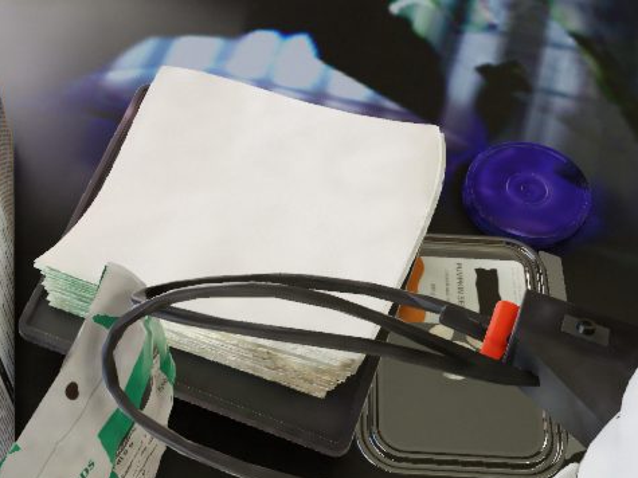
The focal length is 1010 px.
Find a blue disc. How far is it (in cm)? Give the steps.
Pixel: (545, 206)
Edges: (466, 175), (588, 211)
Apparent size = √((588 - 466)² + (211 - 175)²) = 127 px
Physical size ≈ 8.5 cm
Distance = focal length × physical size / apparent size = 1010 × 8.5 / 127 = 67.6 cm
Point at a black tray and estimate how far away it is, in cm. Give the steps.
Pixel: (266, 407)
Edges: (178, 398), (363, 406)
Apparent size = √((363 - 178)² + (406 - 398)²) = 185 px
Physical size ≈ 10.4 cm
Distance = focal length × physical size / apparent size = 1010 × 10.4 / 185 = 56.8 cm
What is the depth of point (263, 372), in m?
0.566
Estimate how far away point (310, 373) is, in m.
0.549
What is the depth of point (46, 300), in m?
0.601
